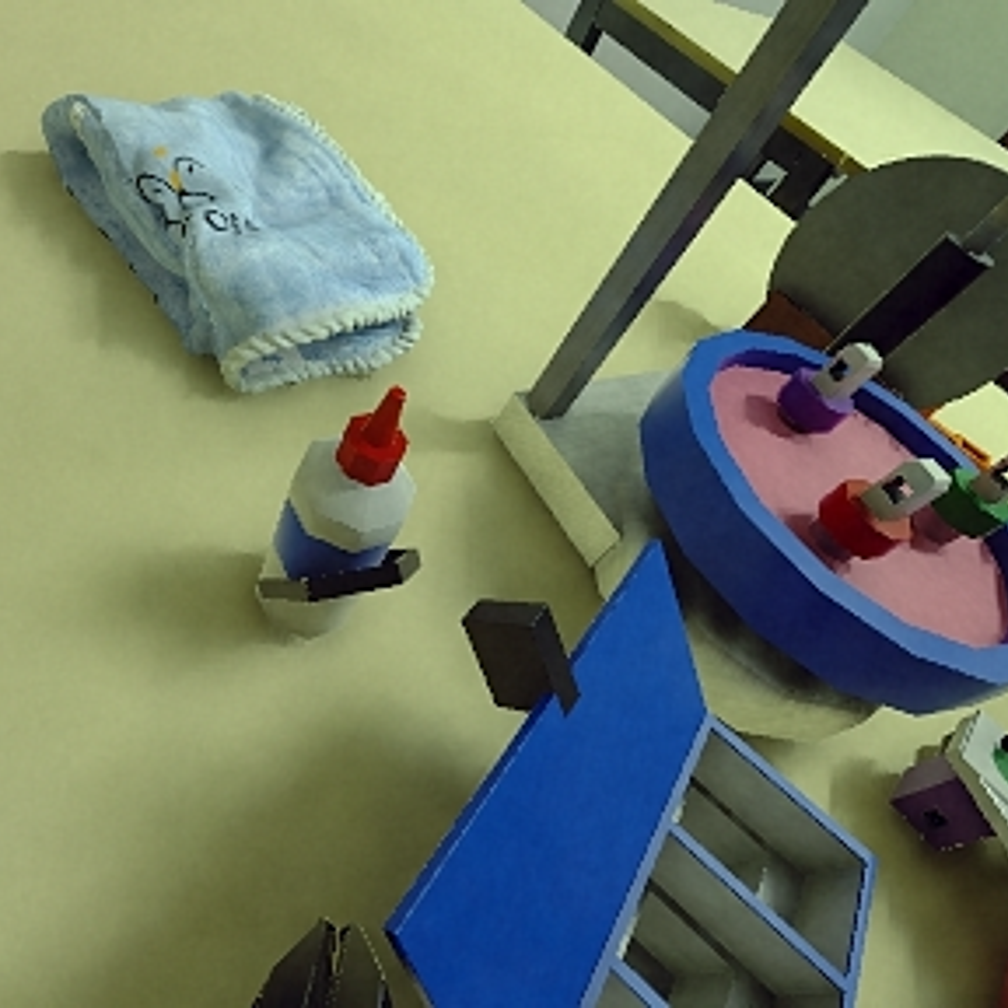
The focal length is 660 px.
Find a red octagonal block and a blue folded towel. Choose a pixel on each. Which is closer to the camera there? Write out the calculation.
Red octagonal block: pixel (869, 530), depth ≈ 20.9 cm
Blue folded towel: pixel (260, 180), depth ≈ 30.3 cm
Comparison: 20.9 < 30.3
Answer: red octagonal block
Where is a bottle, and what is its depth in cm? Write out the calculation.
Pixel: (369, 502)
Opposite edges: (287, 491), (398, 528)
Span in pixels = √((398 − 287)² + (528 − 491)²) = 117 px
Actual span ≈ 3.2 cm
Depth = focal length × actual span ÷ span in pixels = 660 × 3.2 ÷ 117 = 18.1 cm
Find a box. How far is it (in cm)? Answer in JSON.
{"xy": [680, 876], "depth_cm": 17.3}
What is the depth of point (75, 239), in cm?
29.6
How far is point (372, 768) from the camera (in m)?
0.201
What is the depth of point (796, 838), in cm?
19.2
